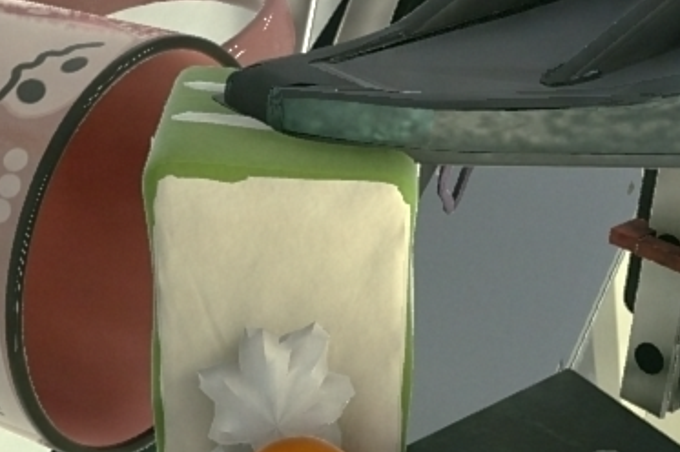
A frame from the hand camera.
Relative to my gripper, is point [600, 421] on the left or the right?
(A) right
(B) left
A

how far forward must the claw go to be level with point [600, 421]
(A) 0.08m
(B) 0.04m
B

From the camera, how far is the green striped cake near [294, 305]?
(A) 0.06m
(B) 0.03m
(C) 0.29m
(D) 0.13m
D

